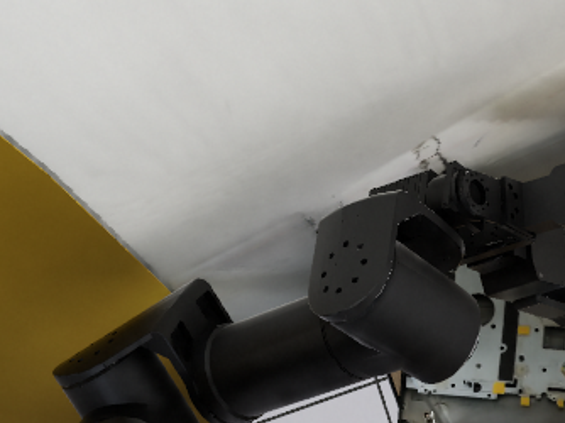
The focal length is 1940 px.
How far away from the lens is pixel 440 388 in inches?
65.84

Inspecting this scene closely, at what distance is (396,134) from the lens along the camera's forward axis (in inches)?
62.28

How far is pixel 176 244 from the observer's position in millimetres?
1649

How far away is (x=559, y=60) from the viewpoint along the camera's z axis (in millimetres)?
1551

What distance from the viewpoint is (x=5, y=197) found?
138.1cm

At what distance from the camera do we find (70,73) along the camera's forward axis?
1230 millimetres

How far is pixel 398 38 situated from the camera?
137.6 cm

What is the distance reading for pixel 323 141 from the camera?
153.2 centimetres

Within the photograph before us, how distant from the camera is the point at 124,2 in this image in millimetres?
1159
